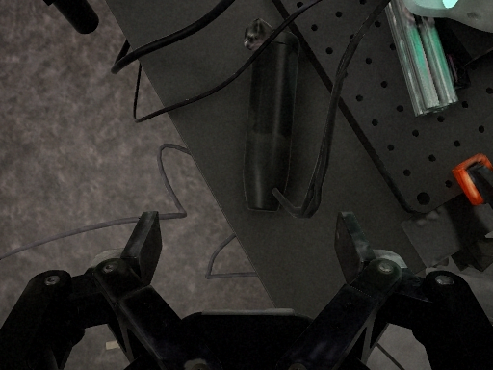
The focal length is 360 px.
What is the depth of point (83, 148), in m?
1.334
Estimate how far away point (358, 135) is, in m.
0.324
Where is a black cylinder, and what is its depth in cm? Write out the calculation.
Position in the image: (263, 173)
Edges: (247, 118), (292, 122)
Apparent span = √((292 − 247)² + (122 − 118)²) = 45 px
Real span ≈ 3.7 cm
Distance = focal length × real span ÷ apparent span = 360 × 3.7 ÷ 45 = 29.6 cm
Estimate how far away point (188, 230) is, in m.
1.283
